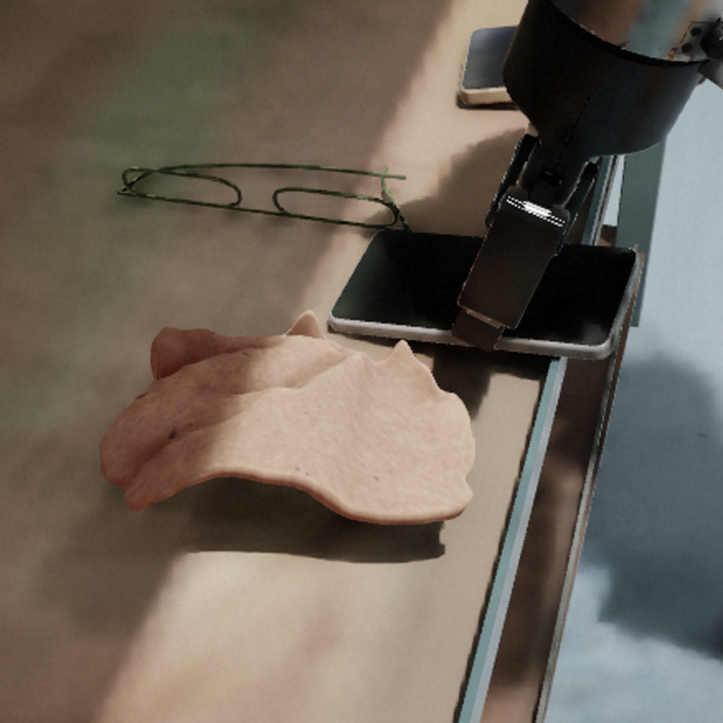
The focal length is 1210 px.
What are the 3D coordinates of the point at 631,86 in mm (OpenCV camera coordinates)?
(101, -103, 452)

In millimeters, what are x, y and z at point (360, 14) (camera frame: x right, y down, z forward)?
(-1, -234, 820)

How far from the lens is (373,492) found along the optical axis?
1.587 ft

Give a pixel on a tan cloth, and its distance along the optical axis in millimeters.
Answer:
[345, 444], 480 millimeters

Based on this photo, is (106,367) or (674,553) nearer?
(106,367)

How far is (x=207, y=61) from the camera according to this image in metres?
0.789

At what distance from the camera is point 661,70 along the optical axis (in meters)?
0.447

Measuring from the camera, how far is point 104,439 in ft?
1.599

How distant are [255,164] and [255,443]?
27.2 centimetres

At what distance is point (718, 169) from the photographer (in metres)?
1.691

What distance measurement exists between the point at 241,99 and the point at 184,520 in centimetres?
32.4

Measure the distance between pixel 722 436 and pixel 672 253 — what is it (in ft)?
1.033

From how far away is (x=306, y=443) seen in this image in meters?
0.474

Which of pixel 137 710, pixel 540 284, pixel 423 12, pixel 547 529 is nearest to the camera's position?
pixel 137 710

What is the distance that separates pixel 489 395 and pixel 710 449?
84.3 cm

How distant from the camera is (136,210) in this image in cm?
68.5

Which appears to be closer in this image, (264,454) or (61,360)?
(264,454)

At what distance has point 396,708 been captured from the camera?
46.1 centimetres
